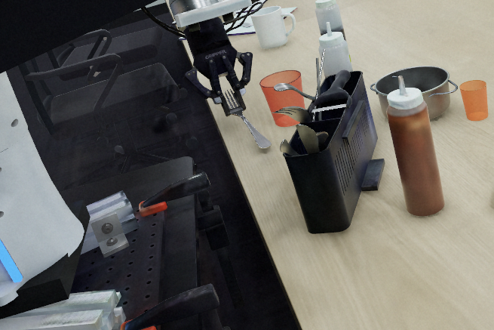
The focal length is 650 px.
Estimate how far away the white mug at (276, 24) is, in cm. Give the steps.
True size ≈ 10.3 cm
Edge pixels: (255, 32), (295, 19)
Size in pixels = √((295 − 255)² + (32 − 19)²) = 42 px
Distance = focal length × true size ÷ size in pixels = 650 × 10.3 ÷ 42 = 159.4 cm
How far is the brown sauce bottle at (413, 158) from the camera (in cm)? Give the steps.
True size ≈ 4.6 cm
Edge pixels: (397, 162), (435, 155)
Size in pixels = √((435 − 397)² + (162 − 155)²) = 39 px
Distance = focal length × true size ÷ size in pixels = 650 × 4.6 ÷ 39 = 76.7 cm
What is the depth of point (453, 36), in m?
1.36
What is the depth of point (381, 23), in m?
1.57
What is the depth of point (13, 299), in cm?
66.0
